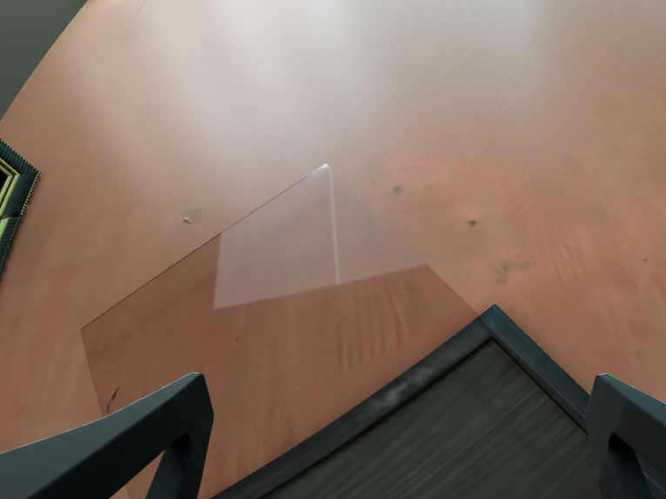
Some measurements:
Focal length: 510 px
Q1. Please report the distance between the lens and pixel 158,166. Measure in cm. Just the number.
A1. 65.6

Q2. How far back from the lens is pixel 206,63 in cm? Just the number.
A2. 79.7

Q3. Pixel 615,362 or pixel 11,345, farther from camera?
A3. pixel 11,345

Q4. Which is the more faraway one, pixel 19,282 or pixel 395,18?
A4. pixel 395,18

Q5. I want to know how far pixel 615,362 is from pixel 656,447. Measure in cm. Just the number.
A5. 30.6

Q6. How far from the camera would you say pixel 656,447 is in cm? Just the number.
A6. 7.4

